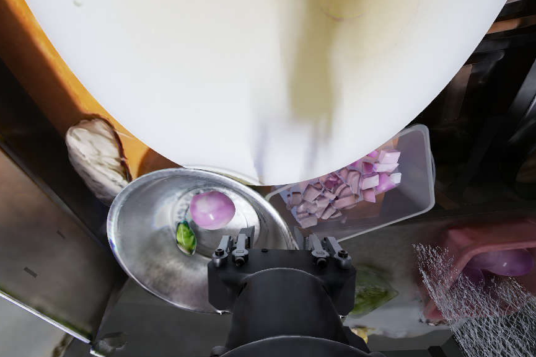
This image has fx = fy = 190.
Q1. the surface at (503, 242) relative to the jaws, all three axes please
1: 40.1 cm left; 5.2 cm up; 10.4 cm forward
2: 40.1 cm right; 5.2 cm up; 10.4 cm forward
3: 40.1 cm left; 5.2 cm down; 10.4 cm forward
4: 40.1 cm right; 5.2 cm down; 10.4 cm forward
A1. 4

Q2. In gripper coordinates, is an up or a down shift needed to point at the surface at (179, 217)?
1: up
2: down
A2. 2

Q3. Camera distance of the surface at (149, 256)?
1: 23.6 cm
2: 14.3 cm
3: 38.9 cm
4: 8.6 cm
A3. 3

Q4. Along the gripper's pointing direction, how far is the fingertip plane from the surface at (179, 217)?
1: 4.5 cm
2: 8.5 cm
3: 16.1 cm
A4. 3

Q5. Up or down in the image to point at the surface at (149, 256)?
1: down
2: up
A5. 1

